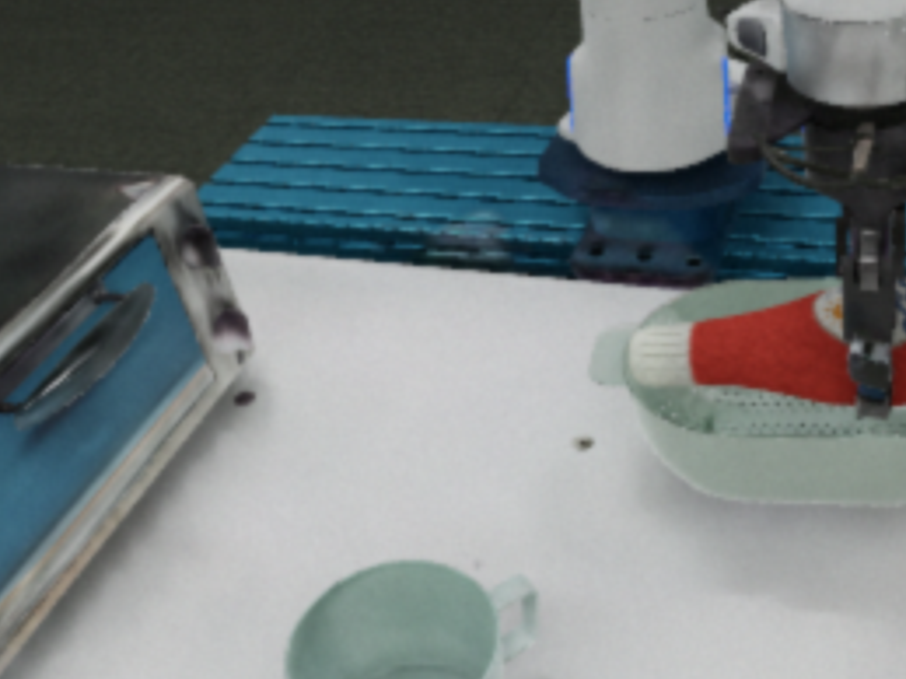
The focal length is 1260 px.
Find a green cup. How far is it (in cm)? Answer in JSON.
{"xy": [376, 652], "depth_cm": 80.1}
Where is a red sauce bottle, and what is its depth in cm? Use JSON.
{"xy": [708, 355], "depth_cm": 79.1}
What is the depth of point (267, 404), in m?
1.07
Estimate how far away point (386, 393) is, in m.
1.06
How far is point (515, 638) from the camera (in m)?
0.78
